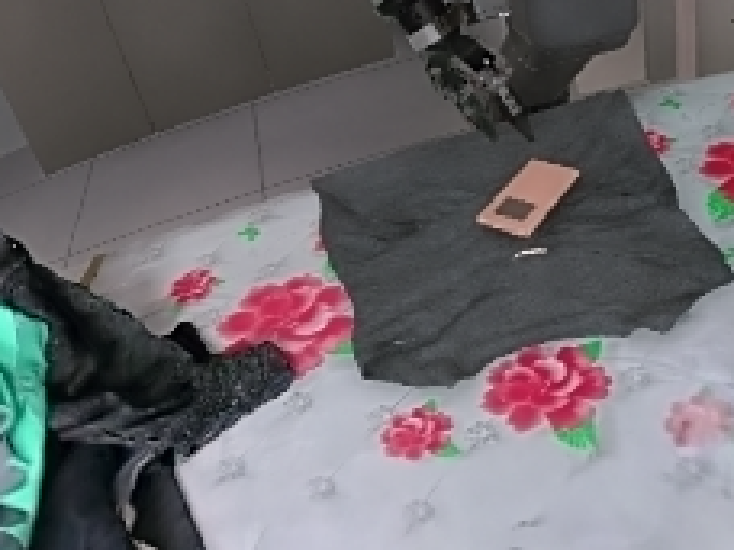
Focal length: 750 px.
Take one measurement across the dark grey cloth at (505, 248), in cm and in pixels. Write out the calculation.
True span ≈ 45.0 cm
Opposite edges: (347, 295), (679, 198)
Span in the image = √((679 - 347)² + (295 - 198)²) = 346 px
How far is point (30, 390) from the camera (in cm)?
72.2
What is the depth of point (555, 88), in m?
1.52
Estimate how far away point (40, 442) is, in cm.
69.8
